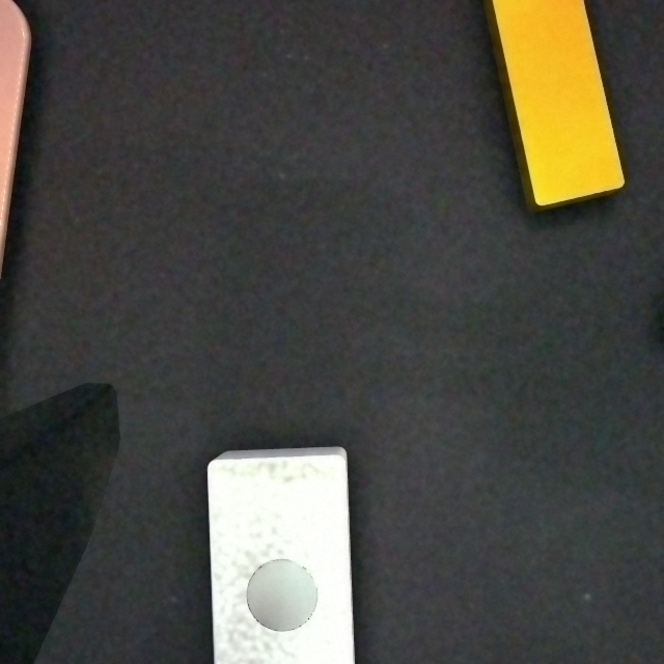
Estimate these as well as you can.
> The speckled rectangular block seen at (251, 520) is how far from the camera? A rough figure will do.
Approximately 19cm.
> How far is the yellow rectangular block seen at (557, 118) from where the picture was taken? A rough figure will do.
Approximately 21cm.
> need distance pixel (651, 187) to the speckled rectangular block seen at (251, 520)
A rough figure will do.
Approximately 15cm.
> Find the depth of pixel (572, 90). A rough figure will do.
Approximately 21cm.
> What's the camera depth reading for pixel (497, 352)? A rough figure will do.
Approximately 21cm.
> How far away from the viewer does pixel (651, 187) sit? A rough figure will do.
Approximately 21cm.
